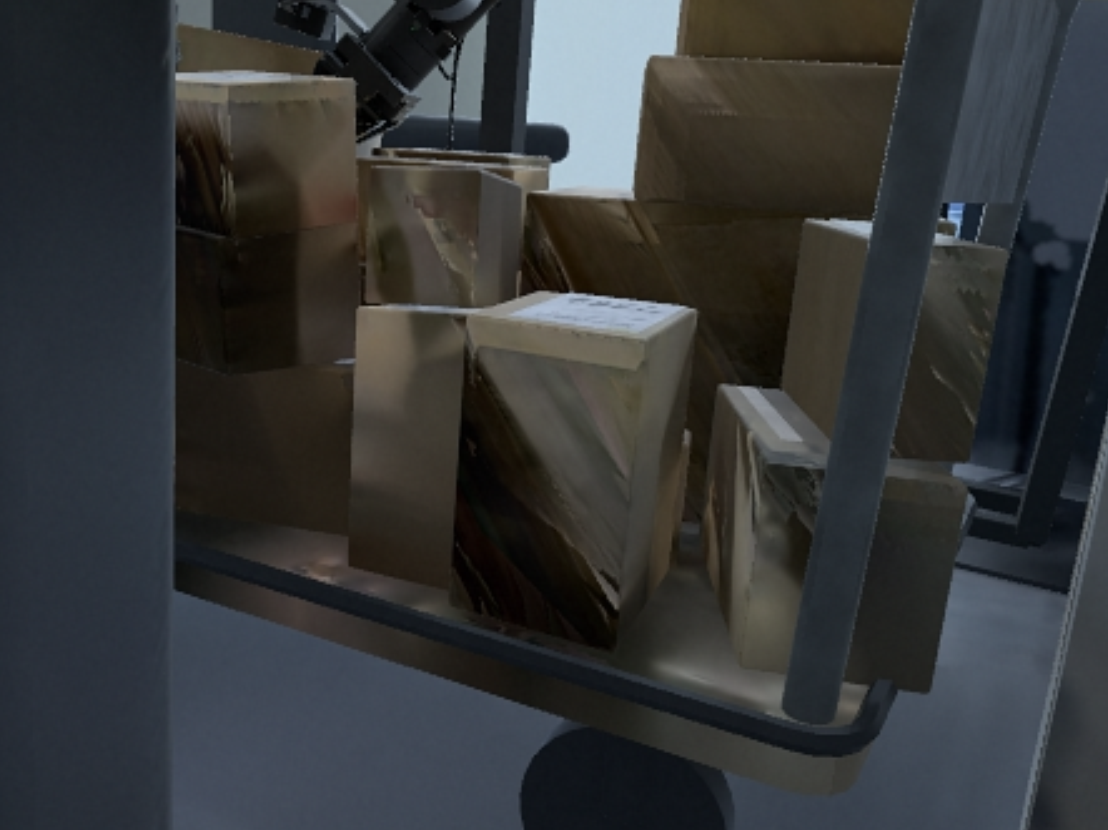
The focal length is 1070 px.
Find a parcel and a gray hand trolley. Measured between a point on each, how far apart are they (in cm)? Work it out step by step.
Parcel: at (557, 462), depth ≈ 59.6 cm
Gray hand trolley: at (996, 63), depth ≈ 59.4 cm
Gap in the image plane ≈ 32.8 cm
Depth gap = 59.6 − 59.4 = 0.2 cm
Straight-line distance = √(gap in the image plane² + depth gap²) = √(32.8² + 0.2²) = 32.8 cm
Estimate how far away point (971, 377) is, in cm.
57.7
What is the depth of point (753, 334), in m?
0.779
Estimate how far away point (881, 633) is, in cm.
57.4
